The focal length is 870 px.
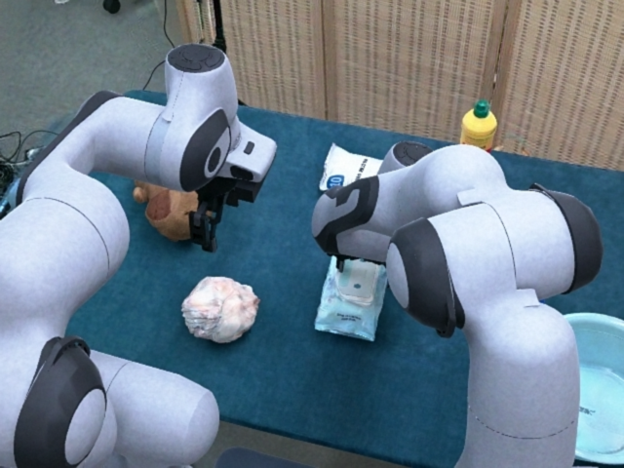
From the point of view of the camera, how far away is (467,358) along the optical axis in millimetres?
1500

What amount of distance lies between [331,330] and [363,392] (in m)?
0.123

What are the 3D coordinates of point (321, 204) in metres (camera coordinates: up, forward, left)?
(0.042, 1.240, -0.013)

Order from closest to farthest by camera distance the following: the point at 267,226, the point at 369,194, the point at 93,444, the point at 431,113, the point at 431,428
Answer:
the point at 93,444 < the point at 369,194 < the point at 431,428 < the point at 267,226 < the point at 431,113

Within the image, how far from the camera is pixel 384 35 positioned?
235.6cm

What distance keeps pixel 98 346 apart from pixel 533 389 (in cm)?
93.4

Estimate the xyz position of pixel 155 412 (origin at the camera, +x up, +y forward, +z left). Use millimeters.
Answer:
(-211, 1025, 185)

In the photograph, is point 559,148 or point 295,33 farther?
point 295,33

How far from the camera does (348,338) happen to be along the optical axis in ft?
5.020

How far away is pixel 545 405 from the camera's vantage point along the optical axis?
2.670 feet

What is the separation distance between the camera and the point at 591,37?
2027 millimetres

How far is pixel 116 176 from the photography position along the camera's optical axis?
1783 mm

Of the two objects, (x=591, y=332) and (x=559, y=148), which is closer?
(x=591, y=332)

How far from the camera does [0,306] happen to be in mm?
740

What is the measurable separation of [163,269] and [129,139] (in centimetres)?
64.5

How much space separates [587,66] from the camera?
6.850ft

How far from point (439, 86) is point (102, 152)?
152.8cm

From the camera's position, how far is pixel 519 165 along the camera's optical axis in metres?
1.773

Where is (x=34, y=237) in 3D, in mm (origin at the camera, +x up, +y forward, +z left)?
(-3, 763, 244)

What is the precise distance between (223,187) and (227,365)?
428 millimetres

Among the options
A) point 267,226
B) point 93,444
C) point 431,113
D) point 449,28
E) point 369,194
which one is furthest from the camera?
point 431,113

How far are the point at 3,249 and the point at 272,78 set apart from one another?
6.606ft

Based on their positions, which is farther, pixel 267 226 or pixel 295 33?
pixel 295 33
